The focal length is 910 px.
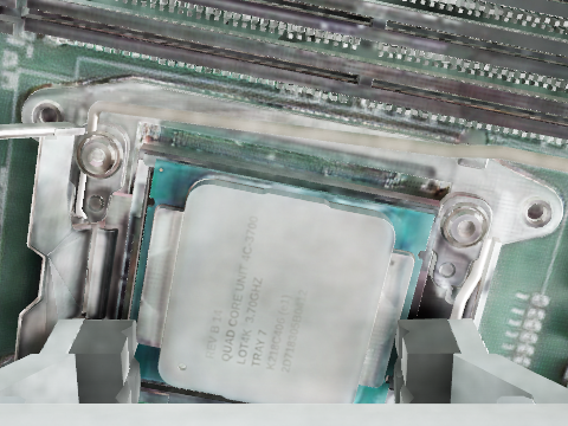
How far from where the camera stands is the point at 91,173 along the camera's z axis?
170 mm

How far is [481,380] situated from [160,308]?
0.061 meters

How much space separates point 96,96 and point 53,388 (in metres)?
0.053

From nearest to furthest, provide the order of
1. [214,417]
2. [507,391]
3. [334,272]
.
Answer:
[214,417] → [507,391] → [334,272]

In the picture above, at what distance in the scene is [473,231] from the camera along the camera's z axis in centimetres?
17.1

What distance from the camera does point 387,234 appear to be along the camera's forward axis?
167 mm

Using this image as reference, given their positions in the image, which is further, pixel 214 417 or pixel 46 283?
pixel 46 283

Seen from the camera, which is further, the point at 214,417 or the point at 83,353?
the point at 83,353

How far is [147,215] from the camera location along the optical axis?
170 mm

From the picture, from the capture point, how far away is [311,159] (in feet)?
0.570

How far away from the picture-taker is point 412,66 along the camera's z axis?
168mm

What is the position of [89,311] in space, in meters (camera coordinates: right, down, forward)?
(-0.038, 0.019, 0.178)

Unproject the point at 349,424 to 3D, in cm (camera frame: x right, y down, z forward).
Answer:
(0.9, 2.8, 12.0)

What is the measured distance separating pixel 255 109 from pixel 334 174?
20 millimetres

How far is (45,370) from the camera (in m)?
0.154

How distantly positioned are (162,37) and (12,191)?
4.3 centimetres

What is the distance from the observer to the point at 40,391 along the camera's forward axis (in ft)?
0.504
